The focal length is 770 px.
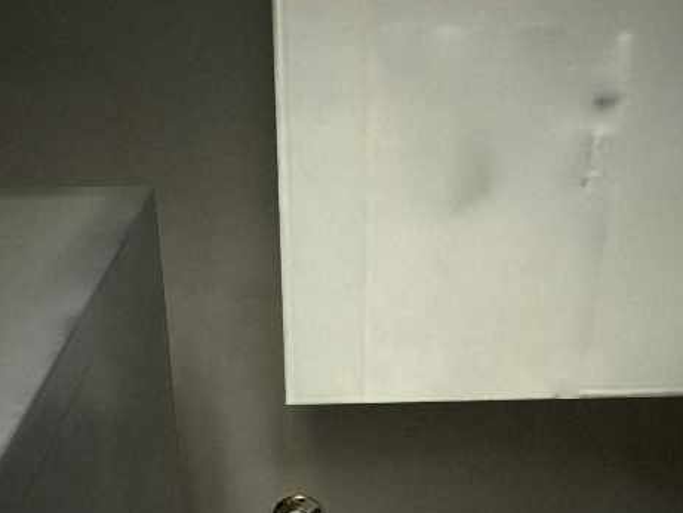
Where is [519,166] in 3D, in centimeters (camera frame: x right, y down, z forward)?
(14.3, -7.2, 61.9)

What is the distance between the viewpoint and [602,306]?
671 millimetres

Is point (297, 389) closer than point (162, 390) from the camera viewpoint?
No

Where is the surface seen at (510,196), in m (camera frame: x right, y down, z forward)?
(0.138, -0.049, 0.628)

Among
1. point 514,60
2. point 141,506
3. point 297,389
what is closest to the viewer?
point 141,506

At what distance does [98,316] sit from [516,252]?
365mm

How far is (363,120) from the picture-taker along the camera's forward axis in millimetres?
599

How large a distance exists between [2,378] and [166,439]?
0.985 ft

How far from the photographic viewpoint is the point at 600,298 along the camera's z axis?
66.8 centimetres

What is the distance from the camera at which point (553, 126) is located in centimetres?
60.7

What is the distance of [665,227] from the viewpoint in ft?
2.115

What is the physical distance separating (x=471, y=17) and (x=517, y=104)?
77 millimetres

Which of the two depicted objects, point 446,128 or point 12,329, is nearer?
point 12,329

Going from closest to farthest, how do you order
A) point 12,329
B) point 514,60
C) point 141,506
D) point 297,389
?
point 12,329, point 141,506, point 514,60, point 297,389

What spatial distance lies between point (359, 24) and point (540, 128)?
0.164m

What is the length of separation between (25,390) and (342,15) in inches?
14.47

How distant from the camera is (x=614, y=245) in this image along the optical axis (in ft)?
2.129

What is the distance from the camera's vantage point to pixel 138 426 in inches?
19.86

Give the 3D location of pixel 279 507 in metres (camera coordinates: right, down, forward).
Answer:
(-0.089, 0.362, 1.121)

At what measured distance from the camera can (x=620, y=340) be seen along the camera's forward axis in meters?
0.684

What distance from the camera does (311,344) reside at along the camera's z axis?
67.3 cm

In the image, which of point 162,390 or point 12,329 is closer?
point 12,329

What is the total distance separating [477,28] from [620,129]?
142mm
